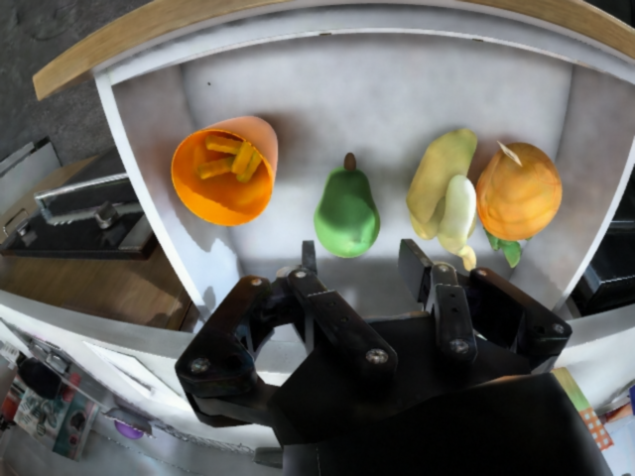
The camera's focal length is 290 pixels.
(1) Do I correct left or right to get aligned with the orange toy fruit?
Solution: right
(2) Is the gripper to the left of the spot at pixel (461, 61) in the image? Write 1 for yes and 0 for no.
Solution: 1
(3) to reach the spot at pixel (213, 213) do the jaws go right? Write 1 for yes and 0 for no.
Solution: 0
(4) What is the projected distance from the fingertips to the orange toy fruit along the approach direction in cm?
Solution: 1.2
(5) How far above or below the gripper's pointing line is the orange toy fruit in the wrist camera image in cm? Count up as positive.
Solution: 4.1
(6) Determine the axial distance between the fingertips and the green toy pear. Give it in cm.
Solution: 5.1
(7) Do we move right or left to line up with the spot at pixel (166, 225)?
Solution: left
